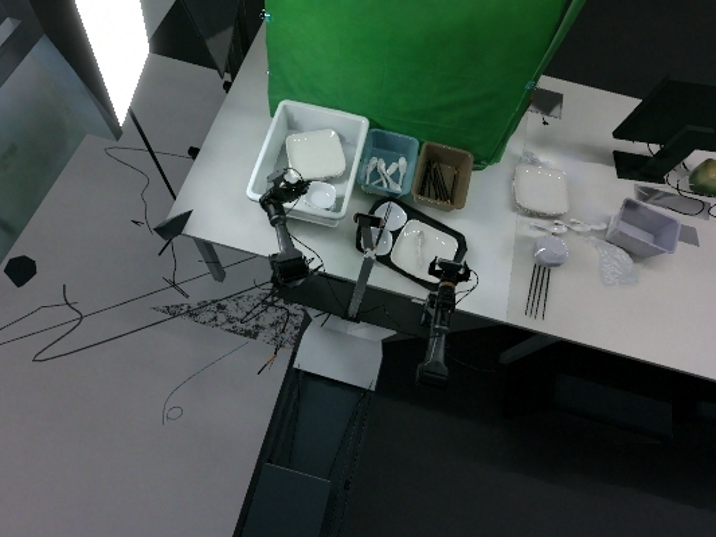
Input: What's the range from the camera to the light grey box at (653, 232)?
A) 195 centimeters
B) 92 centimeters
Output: A
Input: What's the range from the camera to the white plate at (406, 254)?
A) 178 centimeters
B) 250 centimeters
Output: A
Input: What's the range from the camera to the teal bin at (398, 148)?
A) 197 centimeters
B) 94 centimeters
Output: A
